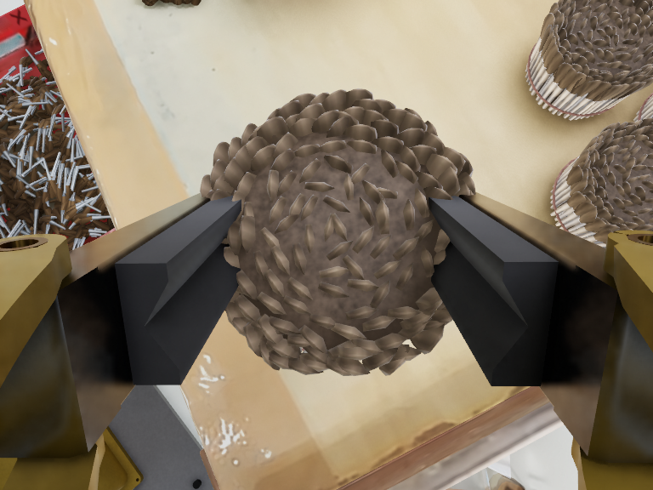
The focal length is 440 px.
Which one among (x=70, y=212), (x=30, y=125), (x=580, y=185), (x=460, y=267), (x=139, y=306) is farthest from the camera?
(x=30, y=125)

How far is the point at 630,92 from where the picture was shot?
0.254 metres

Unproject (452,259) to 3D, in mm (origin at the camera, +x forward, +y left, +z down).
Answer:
(101, -29, 3)

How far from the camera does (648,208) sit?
234 millimetres

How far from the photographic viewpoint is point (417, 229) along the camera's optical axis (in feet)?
0.361

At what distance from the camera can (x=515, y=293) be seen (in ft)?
0.205

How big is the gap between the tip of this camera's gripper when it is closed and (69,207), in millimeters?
458

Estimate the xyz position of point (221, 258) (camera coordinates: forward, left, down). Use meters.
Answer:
(0.104, 0.025, 0.003)

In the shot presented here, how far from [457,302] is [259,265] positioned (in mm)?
47

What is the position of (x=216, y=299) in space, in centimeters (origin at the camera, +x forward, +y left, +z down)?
(9.1, 2.3, 1.1)

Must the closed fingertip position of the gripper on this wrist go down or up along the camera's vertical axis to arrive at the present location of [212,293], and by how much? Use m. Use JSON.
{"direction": "down", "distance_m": 0.017}

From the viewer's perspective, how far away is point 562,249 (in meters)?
0.064

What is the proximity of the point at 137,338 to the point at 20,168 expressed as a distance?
546mm

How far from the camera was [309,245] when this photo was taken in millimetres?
108

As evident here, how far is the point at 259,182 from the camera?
4.49 inches

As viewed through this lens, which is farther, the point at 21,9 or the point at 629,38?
the point at 21,9

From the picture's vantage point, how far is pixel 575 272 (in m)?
0.057

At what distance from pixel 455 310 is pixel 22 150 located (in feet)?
1.883

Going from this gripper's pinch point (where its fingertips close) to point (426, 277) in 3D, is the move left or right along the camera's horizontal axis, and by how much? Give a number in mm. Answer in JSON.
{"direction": "right", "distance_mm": 22}

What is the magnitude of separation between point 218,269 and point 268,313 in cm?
1.8

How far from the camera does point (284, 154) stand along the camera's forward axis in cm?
11.1

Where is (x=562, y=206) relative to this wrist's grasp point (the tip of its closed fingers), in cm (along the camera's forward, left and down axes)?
(13.2, -13.9, -1.6)

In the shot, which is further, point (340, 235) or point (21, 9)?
point (21, 9)

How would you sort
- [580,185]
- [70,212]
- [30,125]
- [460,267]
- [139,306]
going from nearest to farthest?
1. [139,306]
2. [460,267]
3. [580,185]
4. [70,212]
5. [30,125]

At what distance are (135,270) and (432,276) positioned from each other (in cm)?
7.0

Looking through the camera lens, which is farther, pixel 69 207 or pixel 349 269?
pixel 69 207
